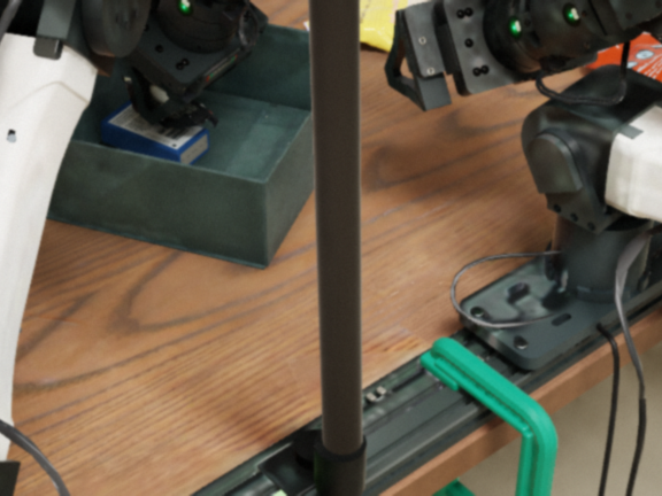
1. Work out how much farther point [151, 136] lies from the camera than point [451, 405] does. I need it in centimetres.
20.8 cm
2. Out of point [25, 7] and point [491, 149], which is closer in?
point [25, 7]
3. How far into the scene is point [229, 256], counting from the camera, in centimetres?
101.7 cm
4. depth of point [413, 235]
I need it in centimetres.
104.2 cm
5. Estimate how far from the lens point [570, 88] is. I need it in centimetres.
88.7 cm
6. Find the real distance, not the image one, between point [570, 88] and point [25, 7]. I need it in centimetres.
36.8 cm
